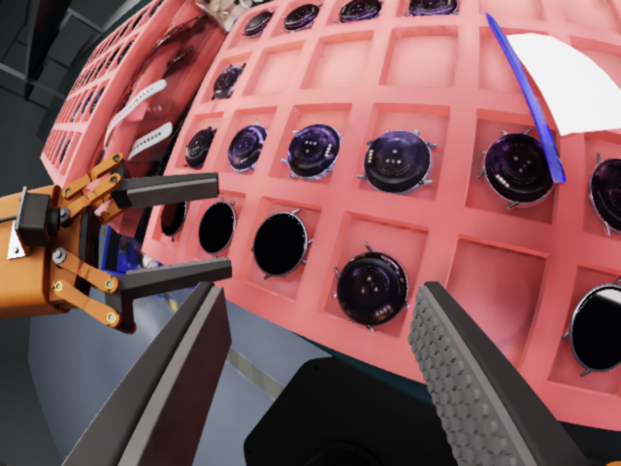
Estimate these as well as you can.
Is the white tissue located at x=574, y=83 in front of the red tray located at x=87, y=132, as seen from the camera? yes
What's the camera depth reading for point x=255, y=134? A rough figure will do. I'd estimate 9 inches.
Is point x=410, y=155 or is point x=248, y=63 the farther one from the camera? Point x=248, y=63, by depth.
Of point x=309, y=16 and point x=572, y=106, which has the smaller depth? The closer one is point x=572, y=106.
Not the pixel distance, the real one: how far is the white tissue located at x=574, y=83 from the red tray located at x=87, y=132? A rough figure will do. Around 18 inches.
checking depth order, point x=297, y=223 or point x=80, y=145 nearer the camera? It's point x=297, y=223.
